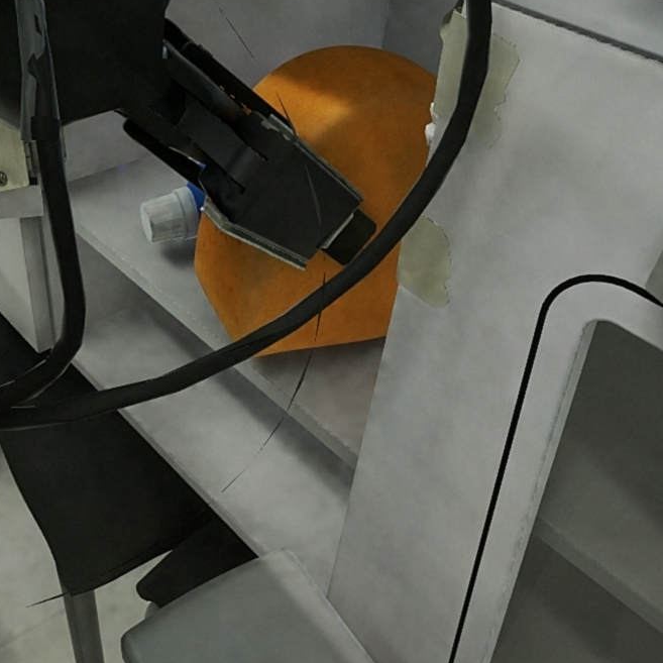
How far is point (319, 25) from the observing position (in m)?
0.48

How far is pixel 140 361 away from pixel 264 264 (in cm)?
21.9

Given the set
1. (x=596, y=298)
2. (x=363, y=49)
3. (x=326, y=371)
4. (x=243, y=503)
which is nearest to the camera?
(x=596, y=298)

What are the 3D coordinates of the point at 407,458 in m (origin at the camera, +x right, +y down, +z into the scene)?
(0.025, 0.041, 0.248)

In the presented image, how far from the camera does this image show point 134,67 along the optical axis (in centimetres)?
18.3

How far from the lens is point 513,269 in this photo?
186 millimetres

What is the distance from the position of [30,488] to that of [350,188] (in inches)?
12.78

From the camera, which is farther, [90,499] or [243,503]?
[90,499]

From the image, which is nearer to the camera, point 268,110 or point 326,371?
point 268,110

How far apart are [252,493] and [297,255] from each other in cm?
20.0

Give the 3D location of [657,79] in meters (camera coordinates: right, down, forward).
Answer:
(0.063, -0.049, 0.143)

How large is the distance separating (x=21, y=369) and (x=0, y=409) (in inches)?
15.07

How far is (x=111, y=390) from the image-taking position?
0.580 feet

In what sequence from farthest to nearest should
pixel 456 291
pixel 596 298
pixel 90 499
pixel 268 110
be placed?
pixel 90 499 > pixel 268 110 > pixel 456 291 > pixel 596 298

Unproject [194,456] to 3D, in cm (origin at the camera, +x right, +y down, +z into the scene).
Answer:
(-7.6, 6.9, 41.2)

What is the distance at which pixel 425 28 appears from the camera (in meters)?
0.51

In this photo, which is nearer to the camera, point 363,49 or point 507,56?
point 507,56

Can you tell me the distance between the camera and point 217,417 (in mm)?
434

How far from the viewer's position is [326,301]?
18.0 cm

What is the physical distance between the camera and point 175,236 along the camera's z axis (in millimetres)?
352

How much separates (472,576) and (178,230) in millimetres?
200

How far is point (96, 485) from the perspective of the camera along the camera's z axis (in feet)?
1.50

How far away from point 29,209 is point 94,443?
0.16 meters
